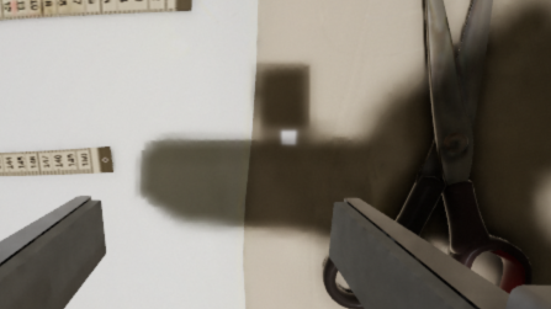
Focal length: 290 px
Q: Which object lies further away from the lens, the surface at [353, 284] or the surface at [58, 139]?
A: the surface at [58, 139]
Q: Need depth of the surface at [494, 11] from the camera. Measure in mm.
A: ~164 mm
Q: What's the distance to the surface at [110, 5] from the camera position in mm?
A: ~158 mm
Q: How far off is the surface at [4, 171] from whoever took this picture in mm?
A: ~167 mm
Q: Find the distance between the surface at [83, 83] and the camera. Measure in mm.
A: ~165 mm
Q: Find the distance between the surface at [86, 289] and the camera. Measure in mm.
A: ~178 mm
